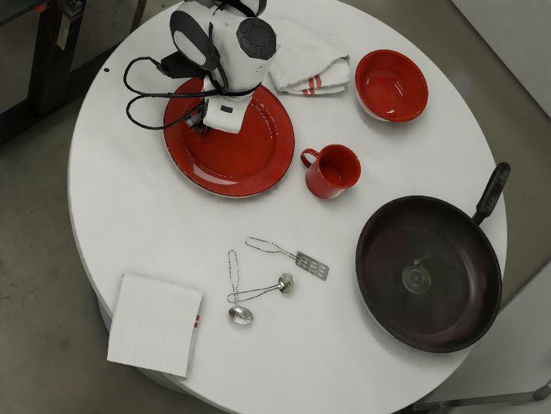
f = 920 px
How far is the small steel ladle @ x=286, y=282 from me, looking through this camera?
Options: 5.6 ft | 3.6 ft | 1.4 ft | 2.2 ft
5.6 ft
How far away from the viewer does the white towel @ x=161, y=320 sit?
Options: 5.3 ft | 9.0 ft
5.3 ft
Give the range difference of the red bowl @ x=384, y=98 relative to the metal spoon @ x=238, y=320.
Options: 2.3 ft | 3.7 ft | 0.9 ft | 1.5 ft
0.9 ft
